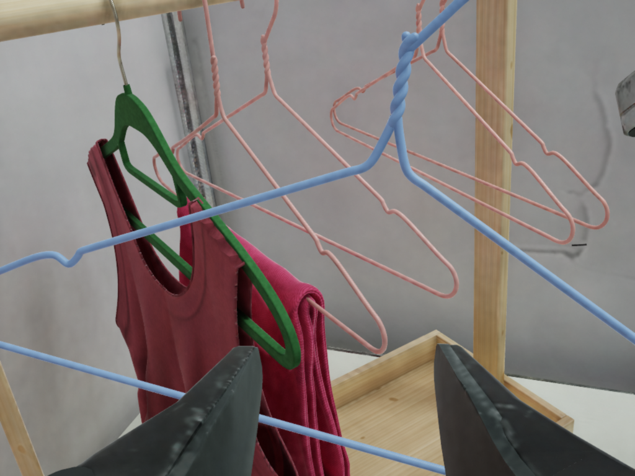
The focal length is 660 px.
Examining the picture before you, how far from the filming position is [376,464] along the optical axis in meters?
0.786

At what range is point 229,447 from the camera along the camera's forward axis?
0.111m

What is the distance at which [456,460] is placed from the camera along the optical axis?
0.402 ft

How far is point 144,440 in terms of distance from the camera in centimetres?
9.2

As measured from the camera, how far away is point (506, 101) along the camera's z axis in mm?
670

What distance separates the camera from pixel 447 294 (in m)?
0.467

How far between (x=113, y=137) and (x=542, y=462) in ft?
1.739

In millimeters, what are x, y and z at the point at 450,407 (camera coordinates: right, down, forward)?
(26, 33, 128)

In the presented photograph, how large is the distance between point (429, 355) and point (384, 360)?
8.4 centimetres

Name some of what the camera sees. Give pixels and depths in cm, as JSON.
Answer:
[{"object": "green hanger", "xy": [136, 109], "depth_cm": 46.9}, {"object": "blue hanger", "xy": [404, 53], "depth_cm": 22.5}, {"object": "pink hanger", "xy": [293, 208], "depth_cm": 45.4}]

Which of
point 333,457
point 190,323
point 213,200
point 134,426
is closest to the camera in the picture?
point 190,323

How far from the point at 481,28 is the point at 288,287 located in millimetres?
354

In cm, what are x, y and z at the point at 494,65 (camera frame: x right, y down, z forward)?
(17.9, -17.4, 66.5)

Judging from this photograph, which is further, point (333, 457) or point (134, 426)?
point (134, 426)

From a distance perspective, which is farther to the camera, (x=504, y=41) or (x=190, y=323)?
(x=504, y=41)

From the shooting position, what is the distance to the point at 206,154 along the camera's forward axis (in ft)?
3.296

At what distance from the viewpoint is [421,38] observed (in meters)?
0.222

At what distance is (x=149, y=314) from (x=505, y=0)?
44.8 cm
